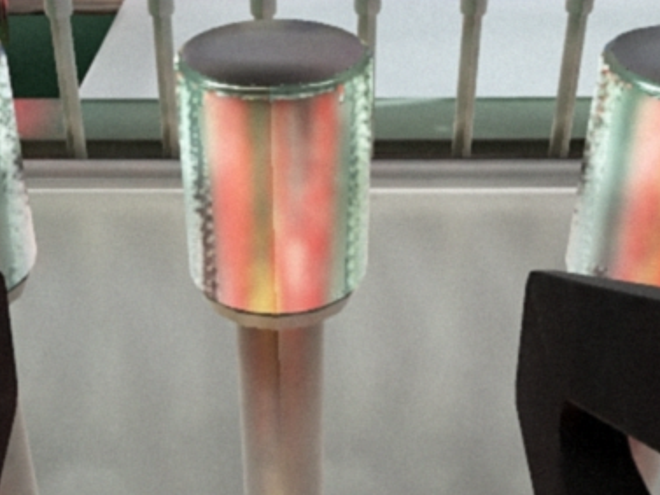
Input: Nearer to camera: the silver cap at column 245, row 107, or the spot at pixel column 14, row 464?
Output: The silver cap at column 245, row 107
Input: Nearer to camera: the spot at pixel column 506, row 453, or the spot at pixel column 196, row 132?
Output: The spot at pixel column 196, row 132
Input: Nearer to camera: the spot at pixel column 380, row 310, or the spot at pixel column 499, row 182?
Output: The spot at pixel column 380, row 310
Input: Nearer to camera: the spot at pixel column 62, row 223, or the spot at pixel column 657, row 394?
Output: The spot at pixel column 657, row 394
